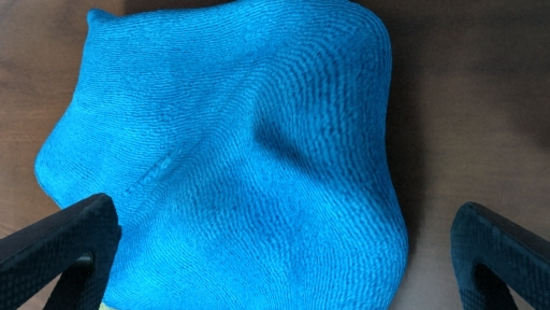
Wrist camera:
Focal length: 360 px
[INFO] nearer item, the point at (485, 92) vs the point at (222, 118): point at (485, 92)
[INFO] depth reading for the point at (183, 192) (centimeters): 14
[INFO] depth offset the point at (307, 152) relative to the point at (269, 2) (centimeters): -4
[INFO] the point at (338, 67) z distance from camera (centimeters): 10
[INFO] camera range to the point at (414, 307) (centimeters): 14
